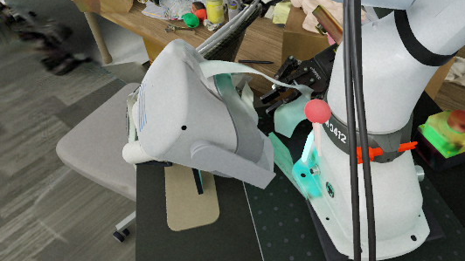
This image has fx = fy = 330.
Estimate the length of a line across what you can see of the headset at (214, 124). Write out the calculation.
True size ≈ 14.7 cm
Opposite edges: (198, 169), (238, 62)
Size in the image = √((238 - 198)² + (169 - 62)²) = 114 px
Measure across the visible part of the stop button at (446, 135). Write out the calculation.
True size ≈ 9.7 cm
Opposite edges: (438, 113), (457, 164)
Size in the image = √((457 - 438)² + (164 - 113)²) = 54 px
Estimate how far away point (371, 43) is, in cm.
35.1
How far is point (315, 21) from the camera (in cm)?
90.0
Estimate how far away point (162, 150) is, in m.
0.357
